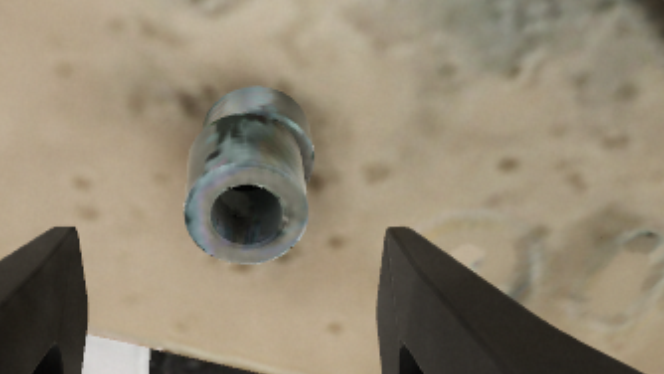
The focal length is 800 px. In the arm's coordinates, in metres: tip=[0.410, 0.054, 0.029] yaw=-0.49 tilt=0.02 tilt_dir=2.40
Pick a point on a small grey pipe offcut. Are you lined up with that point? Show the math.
Small grey pipe offcut: pixel (265, 96)
Going straight down, the gripper lands at: (237, 175)
Error right in the picture ≈ 0.004 m
Error up in the picture ≈ 0.001 m
Picture right, in the arm's axes = (cos(yaw), sin(yaw)) = (cos(-0.49), sin(-0.49)) = (0.882, -0.471)
Picture up, in the arm's axes = (-sin(yaw), cos(yaw)) = (0.471, 0.882)
Move = error right × picture right + error up × picture up = 0.004 × (0.882, -0.471) + 0.001 × (0.471, 0.882) = (0.004, -0.001) m
New position = tip + move = (0.410, 0.054) + (0.004, -0.001) = (0.414, 0.053) m
Length of the move = √(0.004² + (-0.001)²) = 0.004 m
Lined up (within 0.02 m)? 0.004 < 0.02, so yes
